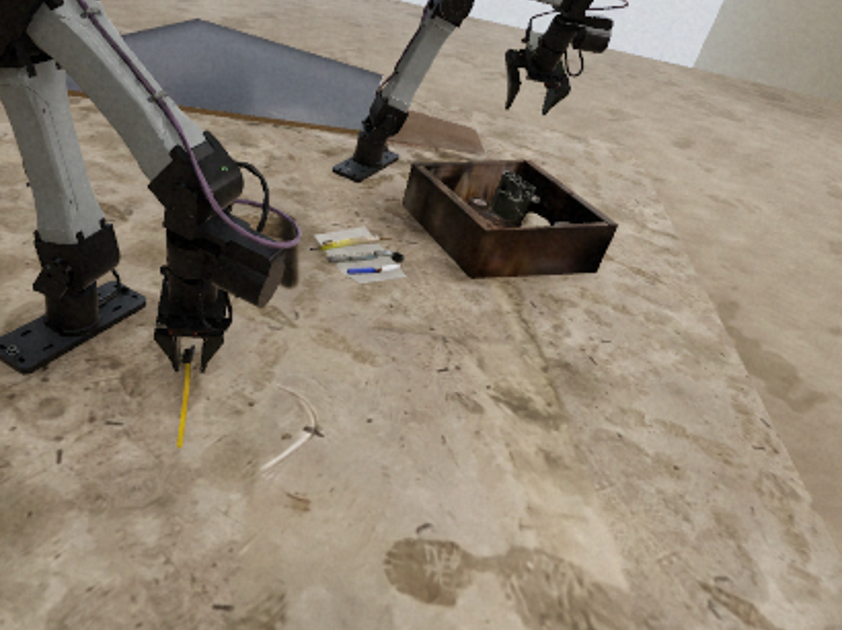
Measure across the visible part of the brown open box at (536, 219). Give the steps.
True size ≈ 36.1 cm
Edges: (416, 219), (613, 219)
Size in pixels = 613 − 416 = 197 px
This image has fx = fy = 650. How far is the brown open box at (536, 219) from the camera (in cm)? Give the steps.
Distance = focal length × true size / size in pixels = 650 × 36.1 / 197 = 119.1 cm
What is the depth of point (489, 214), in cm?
134.7
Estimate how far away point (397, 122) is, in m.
1.38
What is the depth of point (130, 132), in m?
0.64
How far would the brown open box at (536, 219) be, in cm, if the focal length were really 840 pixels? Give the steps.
Distance = focal length × true size / size in pixels = 840 × 36.1 / 197 = 153.9 cm
